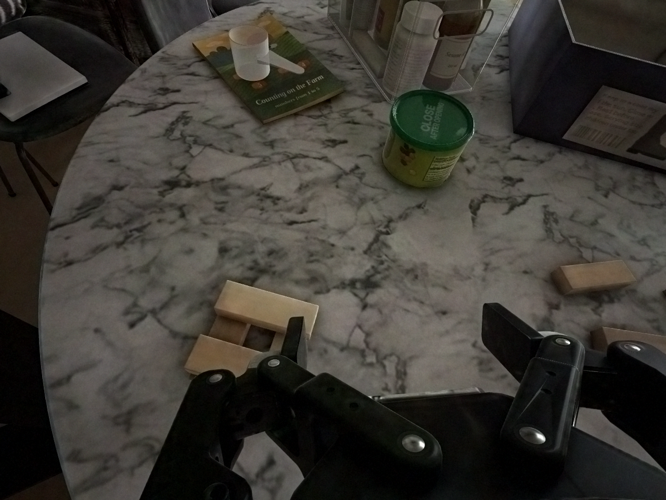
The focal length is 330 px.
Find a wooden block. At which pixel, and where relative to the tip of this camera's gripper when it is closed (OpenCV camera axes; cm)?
(280, 309), offset (-6.9, 1.1, 7.9)

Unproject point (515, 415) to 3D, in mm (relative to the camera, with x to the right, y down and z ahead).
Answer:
(43, 39, 77)

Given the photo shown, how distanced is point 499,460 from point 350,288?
23.0 cm

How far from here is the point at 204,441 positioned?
0.268ft

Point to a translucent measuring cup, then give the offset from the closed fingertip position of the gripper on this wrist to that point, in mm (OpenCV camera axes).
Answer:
[254,65], offset (-127, -264, 238)

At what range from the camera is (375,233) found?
0.34 m

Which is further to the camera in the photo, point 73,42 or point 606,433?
point 73,42

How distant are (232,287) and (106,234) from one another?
143mm

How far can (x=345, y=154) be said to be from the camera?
39.4cm

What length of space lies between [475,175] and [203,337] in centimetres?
34.8

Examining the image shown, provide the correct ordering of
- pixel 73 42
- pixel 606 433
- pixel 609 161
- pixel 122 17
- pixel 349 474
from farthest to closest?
pixel 122 17 → pixel 73 42 → pixel 609 161 → pixel 606 433 → pixel 349 474

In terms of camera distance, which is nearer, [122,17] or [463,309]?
[463,309]

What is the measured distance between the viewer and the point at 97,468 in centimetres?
21.4

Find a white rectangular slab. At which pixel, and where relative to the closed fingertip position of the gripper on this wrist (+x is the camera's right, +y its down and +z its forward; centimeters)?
(23, 67), offset (-78.9, -48.1, 63.7)

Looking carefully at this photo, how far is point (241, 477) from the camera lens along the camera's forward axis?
0.07m

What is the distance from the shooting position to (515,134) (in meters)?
0.45

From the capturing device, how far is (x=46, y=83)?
2.594 ft

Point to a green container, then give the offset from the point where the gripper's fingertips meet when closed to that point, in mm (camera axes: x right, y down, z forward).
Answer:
(442, 116), offset (85, -173, 170)

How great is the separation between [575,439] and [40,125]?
1.04m

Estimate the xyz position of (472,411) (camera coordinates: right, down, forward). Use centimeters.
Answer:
(3.8, 4.4, 8.9)

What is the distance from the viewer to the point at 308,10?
0.57 metres
